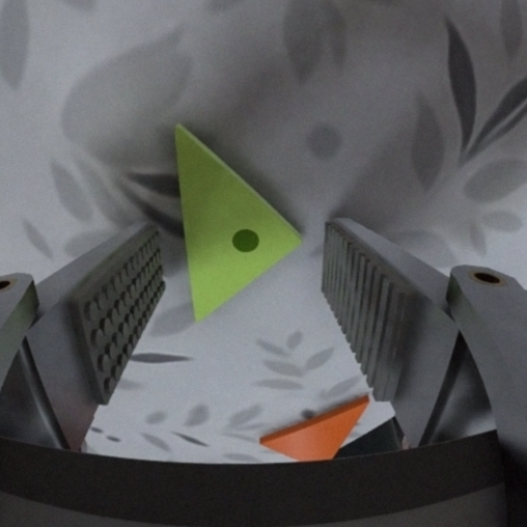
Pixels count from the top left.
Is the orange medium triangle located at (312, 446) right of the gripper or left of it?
right
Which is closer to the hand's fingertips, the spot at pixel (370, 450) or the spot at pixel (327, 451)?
the spot at pixel (327, 451)
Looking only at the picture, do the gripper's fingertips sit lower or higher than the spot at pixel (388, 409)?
higher
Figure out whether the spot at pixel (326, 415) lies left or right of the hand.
right
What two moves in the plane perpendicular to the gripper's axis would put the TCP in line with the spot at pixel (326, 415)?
4.4 cm to the right, 9.5 cm down
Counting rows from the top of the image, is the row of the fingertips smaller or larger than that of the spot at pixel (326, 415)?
smaller
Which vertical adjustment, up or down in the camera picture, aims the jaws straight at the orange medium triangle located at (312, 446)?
down
